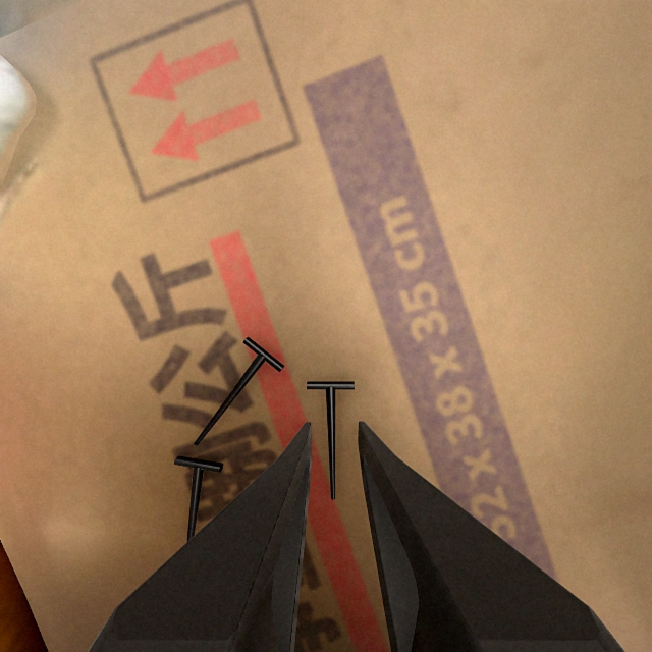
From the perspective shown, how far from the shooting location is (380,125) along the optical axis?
113 mm

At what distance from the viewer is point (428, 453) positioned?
119mm

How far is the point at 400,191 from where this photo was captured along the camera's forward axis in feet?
0.38

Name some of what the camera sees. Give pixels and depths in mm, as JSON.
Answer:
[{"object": "black pin", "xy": [242, 382], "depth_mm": 115}]

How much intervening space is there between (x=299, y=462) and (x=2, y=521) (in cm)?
22.5

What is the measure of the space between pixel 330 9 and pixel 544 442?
0.28 meters

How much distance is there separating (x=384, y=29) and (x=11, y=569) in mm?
405

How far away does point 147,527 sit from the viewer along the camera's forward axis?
125 mm

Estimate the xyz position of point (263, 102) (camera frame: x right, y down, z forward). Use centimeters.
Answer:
(-3.7, -13.1, 11.4)

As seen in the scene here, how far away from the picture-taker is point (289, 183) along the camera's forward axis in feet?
0.38

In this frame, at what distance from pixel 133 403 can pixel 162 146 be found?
0.16 meters

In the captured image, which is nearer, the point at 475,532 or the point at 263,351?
the point at 475,532

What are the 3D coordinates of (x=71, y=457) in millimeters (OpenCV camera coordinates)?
(-161, 84, 124)

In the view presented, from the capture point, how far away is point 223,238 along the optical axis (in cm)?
11.7

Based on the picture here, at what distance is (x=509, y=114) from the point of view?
0.367 ft

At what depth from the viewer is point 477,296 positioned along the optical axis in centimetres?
11.6
